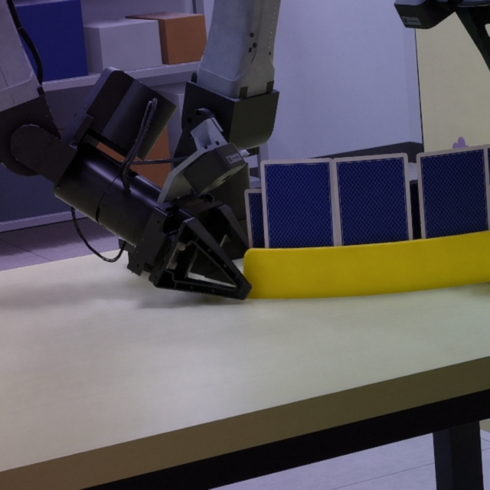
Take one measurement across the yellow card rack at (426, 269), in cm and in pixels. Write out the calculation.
True size ≈ 4.5 cm
Opposite edges: (365, 244), (369, 295)
Size in pixels = √((369 − 365)² + (295 − 244)²) = 51 px
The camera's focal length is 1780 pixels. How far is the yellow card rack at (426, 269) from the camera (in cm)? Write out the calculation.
Distance = focal length × true size / size in pixels = 1780 × 4.5 / 51 = 157.1 cm
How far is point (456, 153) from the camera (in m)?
1.514
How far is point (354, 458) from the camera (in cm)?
341.0
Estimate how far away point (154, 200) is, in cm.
156.3
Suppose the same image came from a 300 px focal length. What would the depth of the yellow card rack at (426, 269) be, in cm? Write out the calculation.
Distance = focal length × true size / size in pixels = 300 × 4.5 / 51 = 26.5 cm
